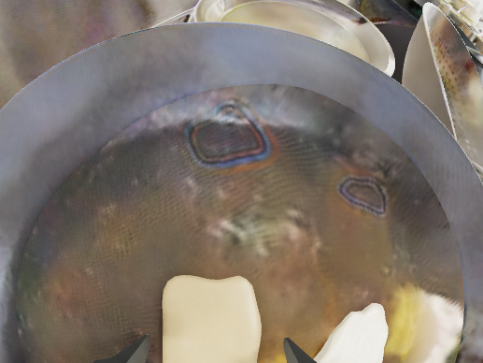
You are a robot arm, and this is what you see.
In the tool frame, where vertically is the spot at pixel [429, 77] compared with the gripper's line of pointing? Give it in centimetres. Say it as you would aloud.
Up nineteen centimetres.
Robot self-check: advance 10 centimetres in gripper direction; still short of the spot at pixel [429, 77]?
No.
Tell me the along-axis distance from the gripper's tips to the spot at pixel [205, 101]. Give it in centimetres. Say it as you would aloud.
Five centimetres.
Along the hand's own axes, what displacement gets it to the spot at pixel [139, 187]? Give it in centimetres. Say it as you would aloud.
Left five centimetres, up seven centimetres and forward three centimetres.
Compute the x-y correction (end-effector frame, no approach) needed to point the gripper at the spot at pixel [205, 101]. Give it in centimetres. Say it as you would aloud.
Left one centimetre and up thirteen centimetres.
